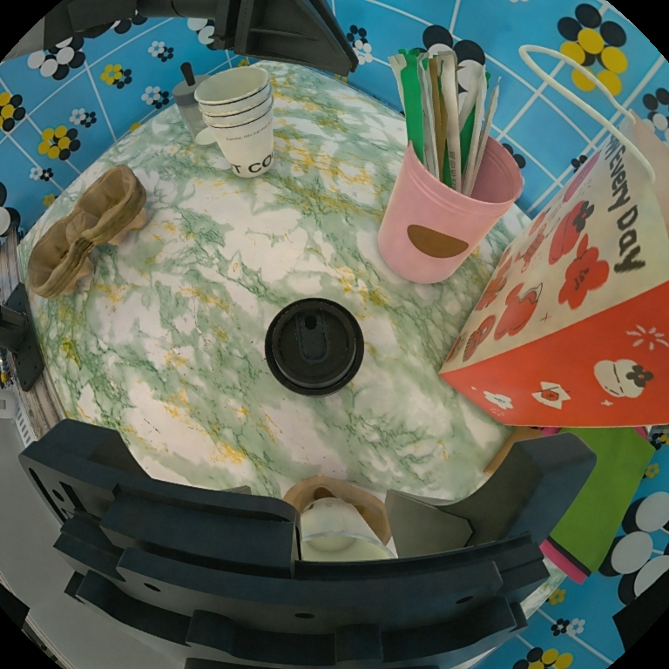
[request] Could you tell me how far apart the cup carrier near (97, 212) and the white wrapped straw near (468, 177) really are?
A) 509.5 cm
B) 231.6 cm
C) 47.9 cm
D) 105.3 cm
[reply] C)
[request] Which is the far one, the cup carrier near (97, 212) or the white wrapped straw near (468, 177)?
A) the white wrapped straw
B) the cup carrier
[reply] B)
[request] Which of the black cup lid near (301, 351) and the spot at (560, 331) is at the front, depth-wise?
A) the black cup lid near (301, 351)
B) the spot at (560, 331)
[reply] B)
[request] In this picture, how far from the camera is the paper cup near (241, 91)?
A) 15.6 cm
B) 27.5 cm
[reply] B)
[request] Give an estimate of the distance between the spot at (645, 312) and the paper cup near (241, 91).
A) 43.7 cm
B) 24.8 cm
[reply] A)
[request] Report the depth value at the spot at (125, 190).
A) 42.5 cm
B) 29.7 cm
[reply] B)
[request] What's the range from the camera to the spot at (645, 312)?
A) 43.9 cm
B) 7.4 cm
C) 24.3 cm
D) 13.4 cm
[reply] B)
